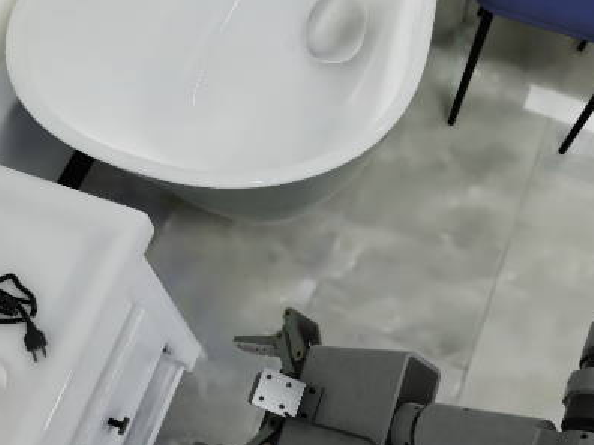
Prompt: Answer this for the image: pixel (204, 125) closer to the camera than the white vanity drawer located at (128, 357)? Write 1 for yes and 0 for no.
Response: 0

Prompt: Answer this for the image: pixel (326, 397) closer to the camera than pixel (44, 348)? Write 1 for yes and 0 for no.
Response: 1

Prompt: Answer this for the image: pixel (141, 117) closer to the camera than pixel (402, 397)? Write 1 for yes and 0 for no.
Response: 0

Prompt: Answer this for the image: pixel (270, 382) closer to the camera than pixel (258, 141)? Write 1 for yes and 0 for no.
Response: 1

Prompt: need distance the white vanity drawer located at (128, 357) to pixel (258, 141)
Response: Approximately 788 millimeters

